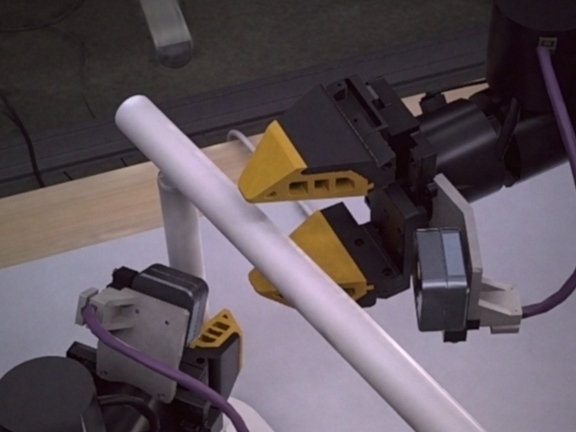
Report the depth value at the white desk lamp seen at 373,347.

That's 0.65 m.

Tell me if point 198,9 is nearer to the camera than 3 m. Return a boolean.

True

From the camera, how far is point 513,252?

That's 1.18 m.

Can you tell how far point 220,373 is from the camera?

Looks like 0.85 m.

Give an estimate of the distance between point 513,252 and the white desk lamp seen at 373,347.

Close to 0.55 m.

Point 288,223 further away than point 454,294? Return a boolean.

True

